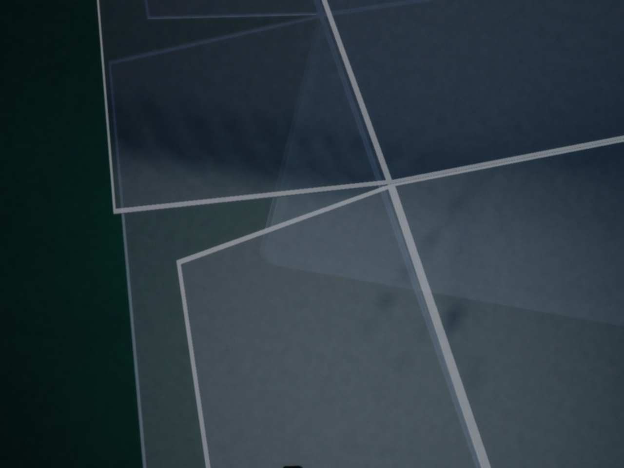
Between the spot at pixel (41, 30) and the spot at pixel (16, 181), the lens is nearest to the spot at pixel (16, 181).
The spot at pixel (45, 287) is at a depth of 14.1 centimetres.
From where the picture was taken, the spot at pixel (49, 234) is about 14.9 centimetres away.
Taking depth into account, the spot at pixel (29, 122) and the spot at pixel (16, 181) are 2.2 centimetres apart.
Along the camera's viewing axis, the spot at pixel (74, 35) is 18.4 centimetres out.
